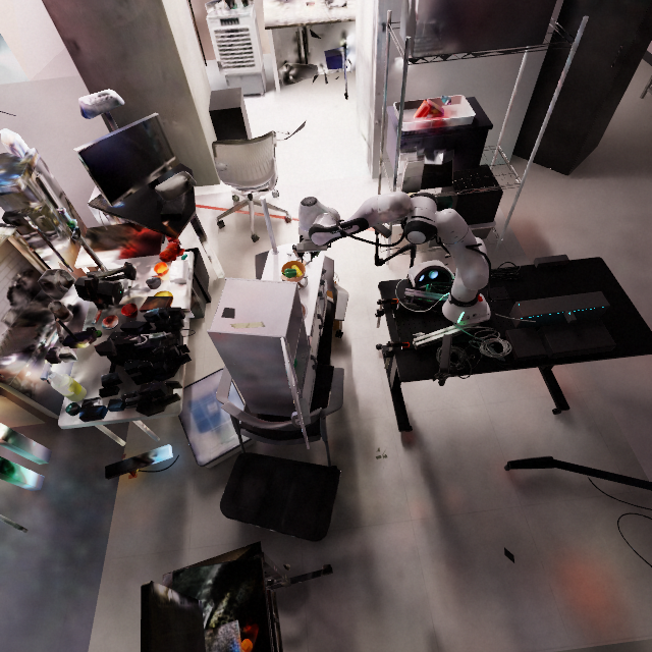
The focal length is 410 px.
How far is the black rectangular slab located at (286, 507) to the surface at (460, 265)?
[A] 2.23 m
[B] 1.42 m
B
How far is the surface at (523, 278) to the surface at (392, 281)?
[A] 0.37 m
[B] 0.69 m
B
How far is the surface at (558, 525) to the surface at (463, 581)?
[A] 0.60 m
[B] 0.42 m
A
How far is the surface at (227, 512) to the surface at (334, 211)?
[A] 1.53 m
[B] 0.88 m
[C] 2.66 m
A
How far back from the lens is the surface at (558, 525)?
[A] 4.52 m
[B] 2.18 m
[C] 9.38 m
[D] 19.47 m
B
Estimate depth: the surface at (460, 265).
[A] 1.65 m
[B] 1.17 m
A
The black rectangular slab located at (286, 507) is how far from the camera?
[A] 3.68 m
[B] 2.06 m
B
